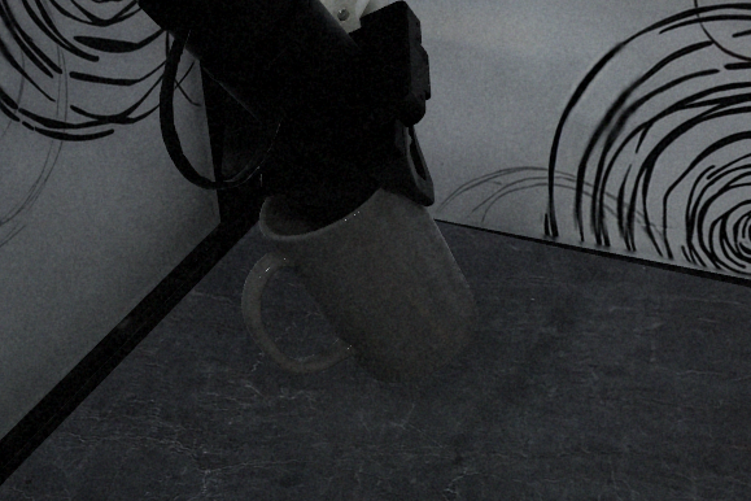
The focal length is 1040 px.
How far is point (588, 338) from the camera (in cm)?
71.4
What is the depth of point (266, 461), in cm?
62.5
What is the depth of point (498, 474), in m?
0.61
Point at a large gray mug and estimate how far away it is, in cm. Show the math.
Location: (344, 261)
Opposite edges: (246, 325), (448, 247)
Size in the image = sqrt((448 - 246)**2 + (325 - 247)**2) = 217 px
Real size ~ 11.5 cm
Depth = focal length * real size / size in the image = 1040 * 11.5 / 217 = 55.1 cm
